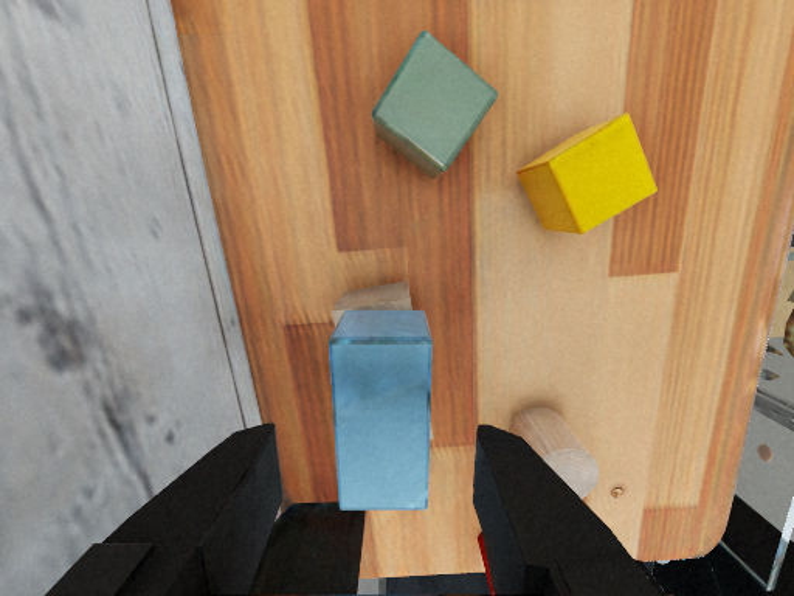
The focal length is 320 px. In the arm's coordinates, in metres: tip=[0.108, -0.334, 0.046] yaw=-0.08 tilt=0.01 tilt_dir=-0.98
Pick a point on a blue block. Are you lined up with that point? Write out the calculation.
Blue block: at (394, 376)
Spot straight below the gripper: (379, 436)
Offset right in the image ≈ 0.004 m
Offset up in the image ≈ 0.019 m
Image right, in the arm's axes = (cos(yaw), sin(yaw)) = (cos(-0.08), sin(-0.08)) = (0.997, -0.080)
Image up, in the arm's axes = (-sin(yaw), cos(yaw)) = (0.080, 0.997)
Move = offset right × image right + offset up × image up = 0.004 × (0.997, -0.080) + 0.019 × (0.080, 0.997) = (0.006, 0.019) m
New position = tip + move = (0.108, -0.334) + (0.006, 0.019) = (0.114, -0.315) m
Length of the move = √(0.006² + 0.019²) = 0.01992 m
Lined up (within 0.02 m)? 0.01992 < 0.02, so yes
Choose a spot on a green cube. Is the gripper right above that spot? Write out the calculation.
Green cube: at (436, 98)
Spot straight below the gripper: (379, 436)
Offset right in the image ≈ 0.018 m
Offset up in the image ≈ 0.100 m
Image right, in the arm's axes = (cos(yaw), sin(yaw)) = (cos(-0.08), sin(-0.08)) = (0.997, -0.080)
Image up, in the arm's axes = (-sin(yaw), cos(yaw)) = (0.080, 0.997)
Move = offset right × image right + offset up × image up = 0.018 × (0.997, -0.080) + 0.100 × (0.080, 0.997) = (0.026, 0.098) m
New position = tip + move = (0.108, -0.334) + (0.026, 0.098) = (0.134, -0.236) m
Length of the move = √(0.026² + 0.098²) = 0.101 m
Lined up (within 0.02 m)? 0.101 ≥ 0.02, so no
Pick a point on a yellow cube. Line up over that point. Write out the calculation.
Yellow cube: at (574, 193)
Spot straight below the gripper: (379, 436)
Offset right in the image ≈ 0.065 m
Offset up in the image ≈ 0.071 m
Image right, in the arm's axes = (cos(yaw), sin(yaw)) = (cos(-0.08), sin(-0.08)) = (0.997, -0.080)
Image up, in the arm's axes = (-sin(yaw), cos(yaw)) = (0.080, 0.997)
Move = offset right × image right + offset up × image up = 0.065 × (0.997, -0.080) + 0.071 × (0.080, 0.997) = (0.070, 0.066) m
New position = tip + move = (0.108, -0.334) + (0.070, 0.066) = (0.178, -0.268) m
Length of the move = √(0.070² + 0.066²) = 0.096 m
Lined up before moving (within 0.02 m)? 0.096 ≥ 0.02, so no
